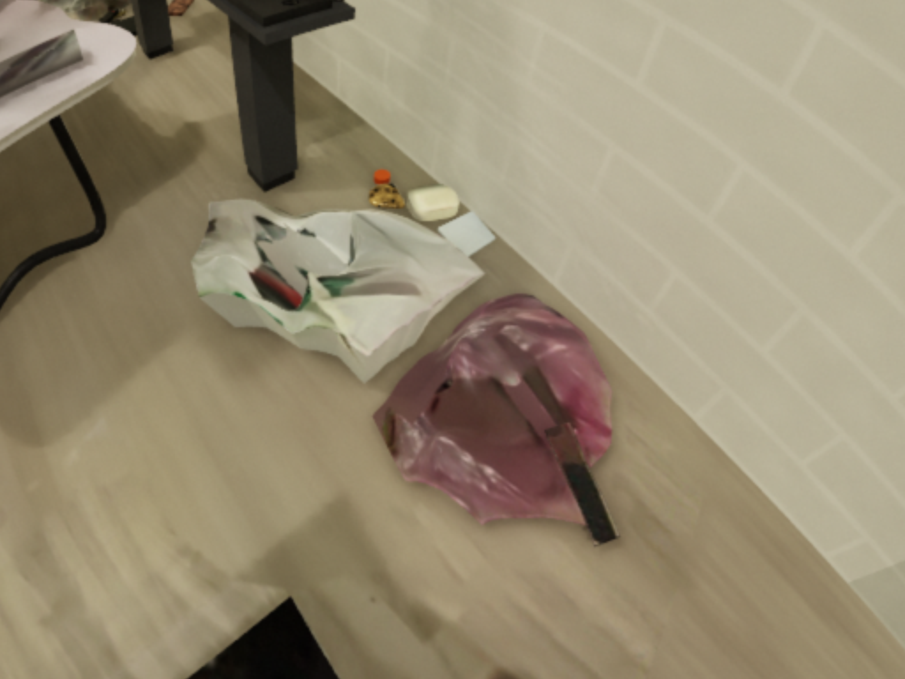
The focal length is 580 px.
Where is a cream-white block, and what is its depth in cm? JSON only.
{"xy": [421, 202], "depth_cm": 71.8}
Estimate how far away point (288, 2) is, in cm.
46.5
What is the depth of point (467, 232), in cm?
71.7
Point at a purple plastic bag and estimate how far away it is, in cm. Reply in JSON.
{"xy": [486, 402], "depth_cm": 55.9}
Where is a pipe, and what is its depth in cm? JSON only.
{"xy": [69, 48], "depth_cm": 40.8}
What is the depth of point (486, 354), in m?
0.569
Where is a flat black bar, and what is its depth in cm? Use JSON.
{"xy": [580, 485], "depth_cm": 52.5}
